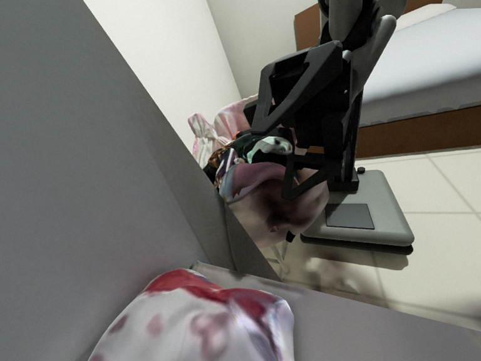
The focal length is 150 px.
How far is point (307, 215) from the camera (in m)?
0.443
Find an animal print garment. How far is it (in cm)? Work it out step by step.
Location: (212, 160)
Edges: (211, 166), (222, 147)
Size in the image = √((222 - 211)² + (166 - 147)²) = 22 px
Actual size ≈ 10.6 cm
Distance = focal length × actual size / size in the image = 150 × 10.6 / 22 = 72.3 cm
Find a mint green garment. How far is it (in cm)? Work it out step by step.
Location: (263, 144)
Edges: (248, 152), (289, 142)
Size in the image = √((289 - 248)² + (152 - 142)²) = 42 px
Actual size ≈ 15.5 cm
Distance = focal length × actual size / size in the image = 150 × 15.5 / 42 = 55.4 cm
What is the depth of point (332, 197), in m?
0.900
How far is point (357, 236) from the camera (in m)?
0.728
